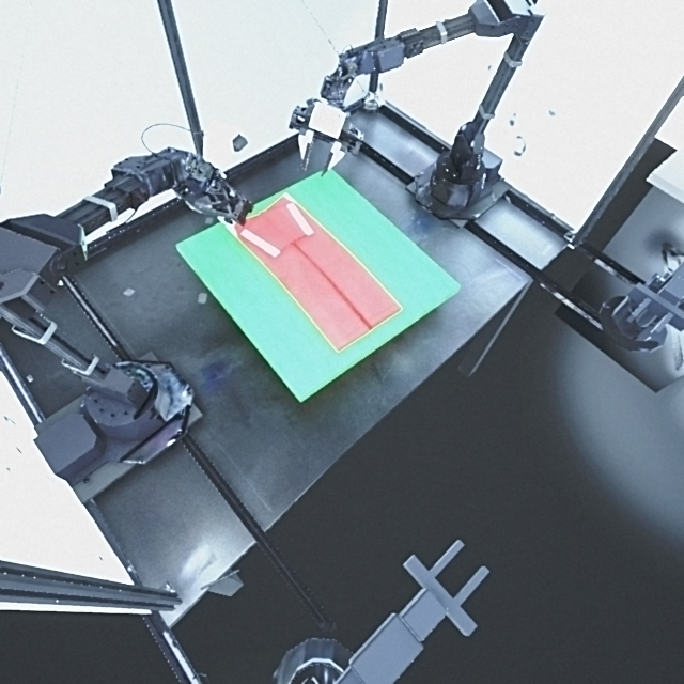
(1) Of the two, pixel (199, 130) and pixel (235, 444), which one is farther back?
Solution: Pixel (199, 130).
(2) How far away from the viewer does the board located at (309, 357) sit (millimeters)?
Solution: 936 millimetres.
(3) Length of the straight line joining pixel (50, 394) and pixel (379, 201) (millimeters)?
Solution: 878 millimetres.
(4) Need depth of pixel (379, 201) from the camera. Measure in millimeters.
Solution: 1256 millimetres.
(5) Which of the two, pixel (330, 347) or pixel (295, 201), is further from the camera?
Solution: Pixel (295, 201).
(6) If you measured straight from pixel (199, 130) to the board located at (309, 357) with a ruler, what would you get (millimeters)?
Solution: 600 millimetres.
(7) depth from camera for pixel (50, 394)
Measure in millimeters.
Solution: 948 millimetres.
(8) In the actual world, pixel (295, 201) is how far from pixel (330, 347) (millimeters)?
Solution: 406 millimetres.
